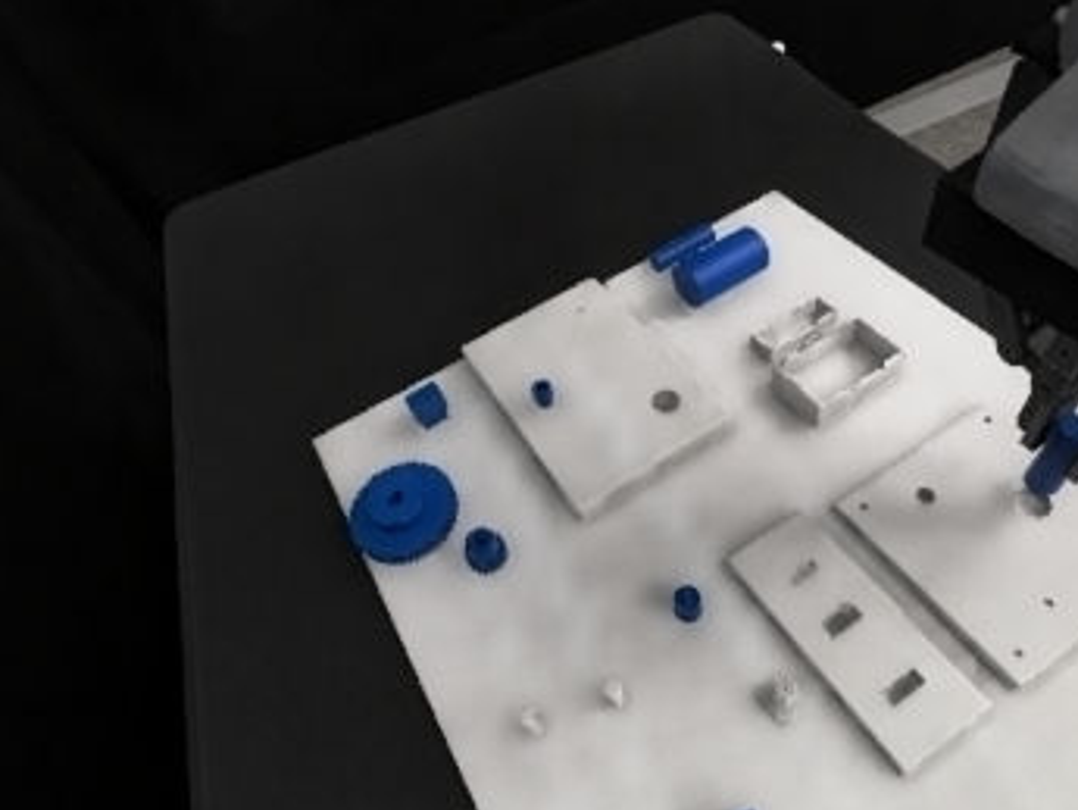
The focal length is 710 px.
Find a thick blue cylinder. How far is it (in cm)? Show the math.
Location: (726, 273)
Edges: (678, 291), (765, 241)
Size in the image = √((765 - 678)² + (291 - 241)²) = 100 px
Actual size ≈ 6.5 cm
Depth = focal length · actual size / size in the image = 710 · 6.5 / 100 = 46.1 cm
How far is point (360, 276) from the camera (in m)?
0.560
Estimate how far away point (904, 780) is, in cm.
29.7
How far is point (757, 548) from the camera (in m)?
0.359
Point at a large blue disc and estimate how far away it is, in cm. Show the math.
Location: (420, 501)
Edges: (364, 553), (443, 474)
Size in the image = √((443 - 364)² + (553 - 474)²) = 112 px
Actual size ≈ 6.1 cm
Depth = focal length · actual size / size in the image = 710 · 6.1 / 112 = 38.7 cm
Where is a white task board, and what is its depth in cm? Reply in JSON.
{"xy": [676, 451], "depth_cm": 39.8}
